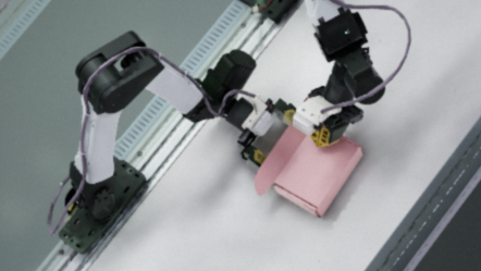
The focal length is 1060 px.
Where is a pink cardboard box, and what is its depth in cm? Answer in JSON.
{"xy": [305, 162], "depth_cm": 200.2}
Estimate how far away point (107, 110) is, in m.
1.779
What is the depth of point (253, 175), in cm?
206.5
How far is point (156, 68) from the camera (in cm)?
177.5
